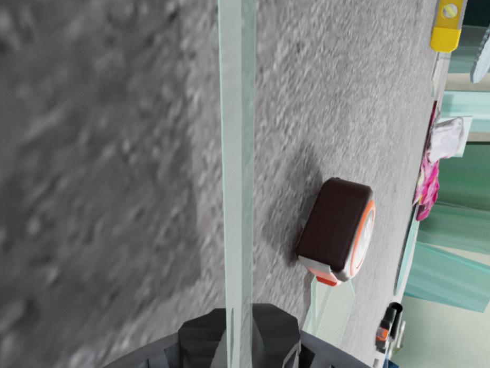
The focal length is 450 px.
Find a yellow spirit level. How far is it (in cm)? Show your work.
Position in the image: (445, 35)
Edges: (437, 2), (465, 8)
Size in the image = √((465 − 437)² + (8 − 2)²) = 29 px
Physical size ≈ 4.0 cm
Distance from the camera = focal length × physical size ÷ size in the image = 450 × 4.0 ÷ 29 = 62.1 cm
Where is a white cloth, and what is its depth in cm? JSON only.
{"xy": [453, 137], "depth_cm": 111.0}
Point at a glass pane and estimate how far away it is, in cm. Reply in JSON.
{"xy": [237, 216], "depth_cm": 6.0}
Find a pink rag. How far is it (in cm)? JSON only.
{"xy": [424, 190], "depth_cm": 118.9}
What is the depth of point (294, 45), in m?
0.207
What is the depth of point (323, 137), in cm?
28.4
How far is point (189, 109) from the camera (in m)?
0.141
